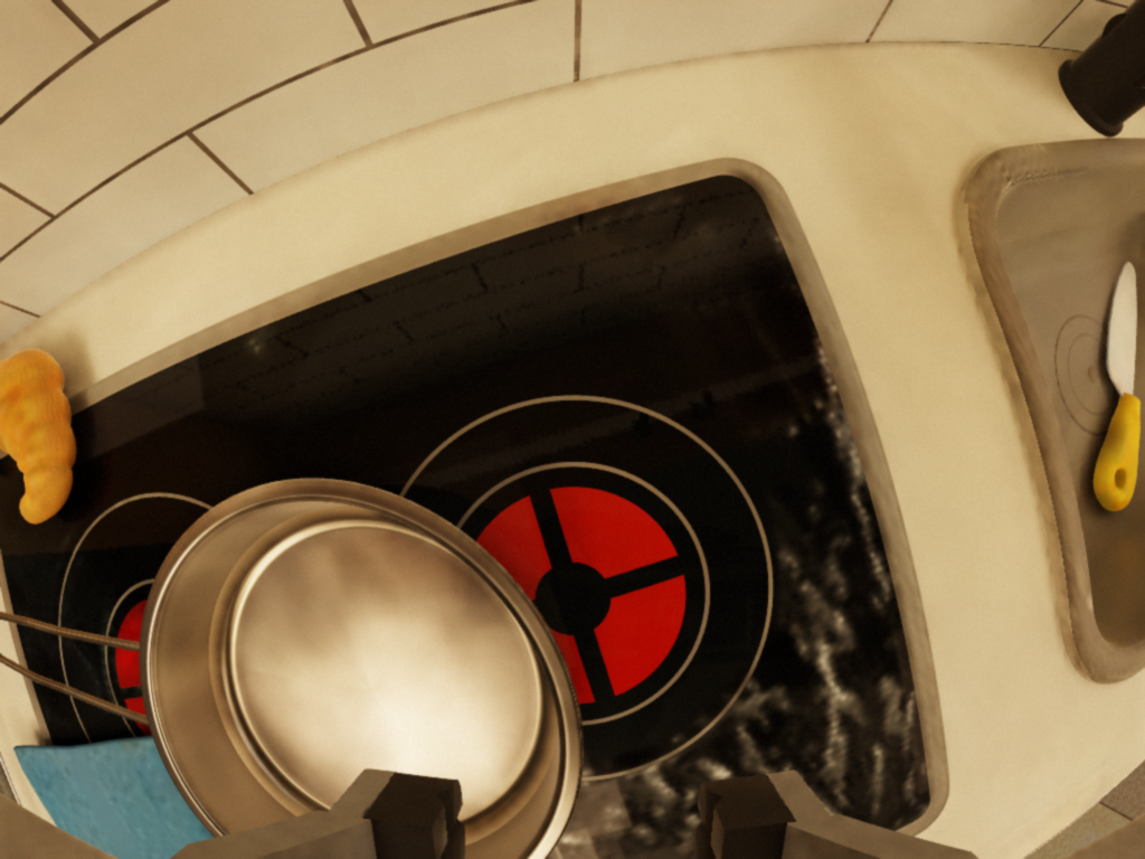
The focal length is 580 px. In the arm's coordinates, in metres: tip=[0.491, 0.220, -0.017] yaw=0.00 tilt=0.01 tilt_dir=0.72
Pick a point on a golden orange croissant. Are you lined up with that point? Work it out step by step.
Golden orange croissant: pixel (40, 449)
Spot straight below the gripper: (580, 771)
Gap right in the image ≈ -0.150 m
Gap up in the image ≈ 0.059 m
Image right, in the arm's axes = (cos(yaw), sin(yaw)) = (cos(0.00), sin(0.00)) = (1.000, 0.000)
Image up, in the arm's axes = (-sin(yaw), cos(yaw)) = (0.000, 1.000)
Move = gap right · image right + gap up · image up = -0.150 · (1.000, 0.000) + 0.059 · (0.000, 1.000) = (-0.150, 0.059) m
Goal = tip + move = (0.491, 0.220) + (-0.150, 0.059) = (0.341, 0.279) m
Length of the move = √((-0.150)² + 0.059²) = 0.161 m
Lined up (within 0.02 m)? 0.161 ≥ 0.02, so no
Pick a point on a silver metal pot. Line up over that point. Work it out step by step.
Silver metal pot: pixel (264, 685)
Spot straight below the gripper: (580, 771)
Gap right in the image ≈ -0.080 m
Gap up in the image ≈ 0.002 m
Image right, in the arm's axes = (cos(yaw), sin(yaw)) = (cos(0.00), sin(0.00)) = (1.000, 0.000)
Image up, in the arm's axes = (-sin(yaw), cos(yaw)) = (0.000, 1.000)
Move = gap right · image right + gap up · image up = -0.080 · (1.000, 0.000) + 0.002 · (0.000, 1.000) = (-0.080, 0.002) m
Goal = tip + move = (0.491, 0.220) + (-0.080, 0.002) = (0.411, 0.222) m
Length of the move = √((-0.080)² + 0.002²) = 0.080 m
Already lined up (within 0.02 m)? 0.080 ≥ 0.02, so no
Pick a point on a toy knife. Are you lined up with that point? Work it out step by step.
Toy knife: pixel (1114, 493)
Spot straight below the gripper: (580, 771)
Gap right in the image ≈ 0.239 m
Gap up in the image ≈ 0.041 m
Image right, in the arm's axes = (cos(yaw), sin(yaw)) = (cos(0.00), sin(0.00)) = (1.000, 0.000)
Image up, in the arm's axes = (-sin(yaw), cos(yaw)) = (0.000, 1.000)
Move = gap right · image right + gap up · image up = 0.239 · (1.000, 0.000) + 0.041 · (0.000, 1.000) = (0.239, 0.041) m
Goal = tip + move = (0.491, 0.220) + (0.239, 0.041) = (0.730, 0.261) m
Length of the move = √(0.239² + 0.041²) = 0.242 m
Lined up (within 0.02 m)? 0.242 ≥ 0.02, so no
